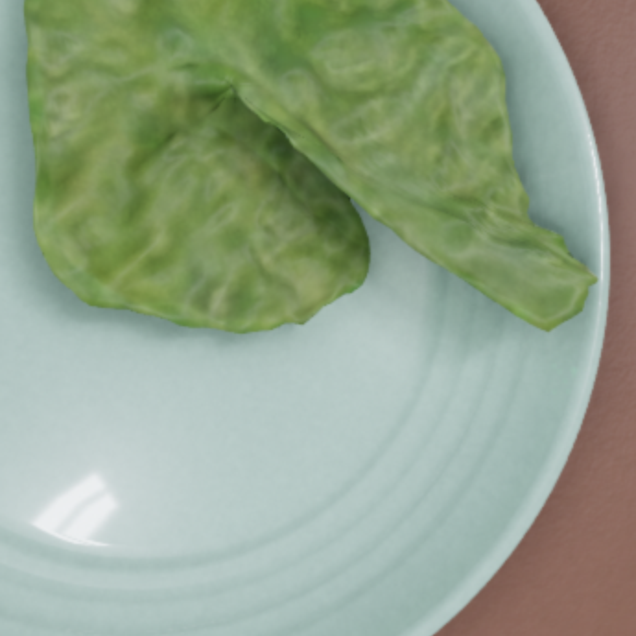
camera to the spot at (448, 472) distance pls
(Unit: metres) No need to be exact. Leave out the unit.

0.17

camera to the spot at (341, 408) distance pls
(Unit: metres) No need to be exact. Leave out the unit.

0.17

camera to the spot at (251, 295) distance pls
(Unit: metres) No need to be exact. Leave out the unit.

0.17

camera to the spot at (111, 161) distance pls
(Unit: metres) No need to be exact. Leave out the unit.

0.16

